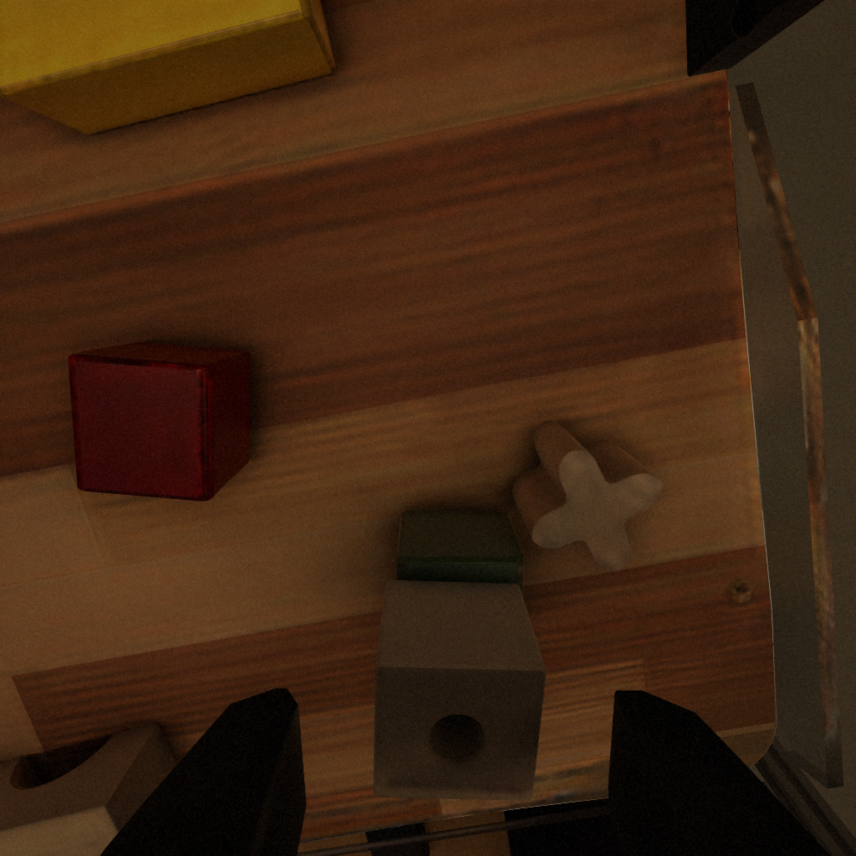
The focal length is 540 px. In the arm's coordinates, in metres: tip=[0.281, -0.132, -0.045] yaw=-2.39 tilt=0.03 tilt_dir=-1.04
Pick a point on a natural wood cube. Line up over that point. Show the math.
Natural wood cube: pixel (471, 640)
Where the gripper would land: (448, 621)
Gap right in the image ≈ 0.003 m
Gap up in the image ≈ 0.011 m (as if seen from straight overhead; perspective puts the point's pixel below the landing spot)
Image right, in the arm's axes = (cos(yaw), sin(yaw)) = (cos(-2.39), sin(-2.39)) = (-0.731, -0.683)
Image up, in the arm's axes = (-sin(yaw), cos(yaw)) = (0.683, -0.731)
Move = gap right · image right + gap up · image up = 0.003 · (-0.731, -0.683) + 0.011 · (0.683, -0.731) = (0.005, -0.010) m
New position = tip + move = (0.281, -0.132) + (0.005, -0.010) = (0.286, -0.142) m
Length of the move = √(0.005² + (-0.010)²) = 0.011 m
Lined up before moving (within 0.02 m)? 0.011 < 0.02, so yes
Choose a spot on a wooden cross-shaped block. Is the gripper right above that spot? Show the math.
Wooden cross-shaped block: pixel (564, 493)
Where the gripper would land: (448, 621)
Gap right in the image ≈ 0.025 m
Gap up in the image ≈ 0.031 m
Image right, in the arm's axes = (cos(yaw), sin(yaw)) = (cos(-2.39), sin(-2.39)) = (-0.731, -0.683)
Image up, in the arm's axes = (-sin(yaw), cos(yaw)) = (0.683, -0.731)
Move = gap right · image right + gap up · image up = 0.025 · (-0.731, -0.683) + 0.031 · (0.683, -0.731) = (0.003, -0.040) m
New position = tip + move = (0.281, -0.132) + (0.003, -0.040) = (0.284, -0.172) m
Length of the move = √(0.003² + (-0.040)²) = 0.040 m
Lined up (within 0.02 m)? 0.040 ≥ 0.02, so no
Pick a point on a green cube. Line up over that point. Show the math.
Green cube: pixel (482, 541)
Where the gripper would land: (448, 621)
Gap right in the image ≈ 0.009 m
Gap up in the image ≈ 0.017 m
Image right, in the arm's axes = (cos(yaw), sin(yaw)) = (cos(-2.39), sin(-2.39)) = (-0.731, -0.683)
Image up, in the arm's axes = (-sin(yaw), cos(yaw)) = (0.683, -0.731)
Move = gap right · image right + gap up · image up = 0.009 · (-0.731, -0.683) + 0.017 · (0.683, -0.731) = (0.005, -0.019) m
New position = tip + move = (0.281, -0.132) + (0.005, -0.019) = (0.286, -0.151) m
Length of the move = √(0.005² + (-0.019)²) = 0.01965 m
Lined up before moving (within 0.02 m)? 0.01965 < 0.02, so yes
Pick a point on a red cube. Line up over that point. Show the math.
Red cube: pixel (200, 430)
Where the gripper would land: (448, 621)
Gap right in the image ≈ -0.053 m
Gap up in the image ≈ 0.046 m
Image right, in the arm's axes = (cos(yaw), sin(yaw)) = (cos(-2.39), sin(-2.39)) = (-0.731, -0.683)
Image up, in the arm's axes = (-sin(yaw), cos(yaw)) = (0.683, -0.731)
Move = gap right · image right + gap up · image up = -0.053 · (-0.731, -0.683) + 0.046 · (0.683, -0.731) = (0.070, 0.003) m
New position = tip + move = (0.281, -0.132) + (0.070, 0.003) = (0.351, -0.129) m
Length of the move = √(0.070² + 0.003²) = 0.070 m
Lined up before moving (within 0.02 m)? 0.070 ≥ 0.02, so no
